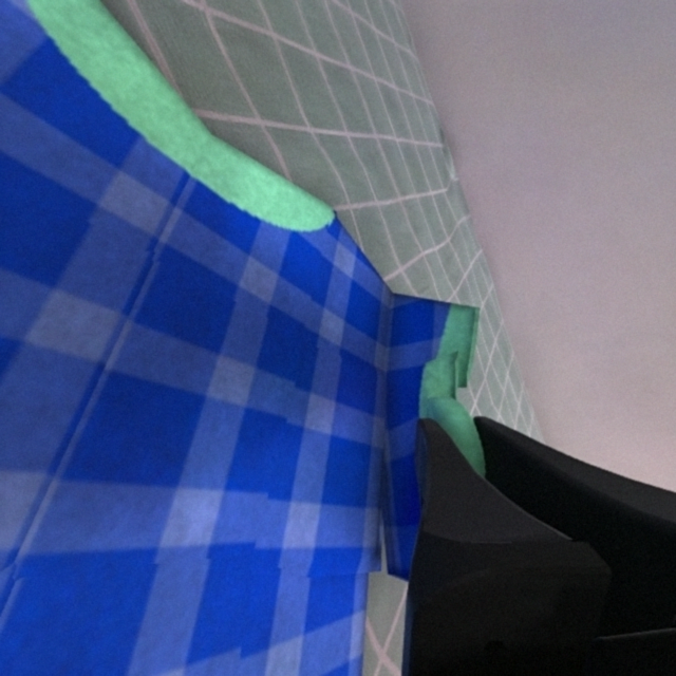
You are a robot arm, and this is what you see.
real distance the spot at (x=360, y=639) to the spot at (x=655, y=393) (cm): 42.8
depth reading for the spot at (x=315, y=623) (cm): 10.6
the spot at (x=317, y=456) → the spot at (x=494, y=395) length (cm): 26.0
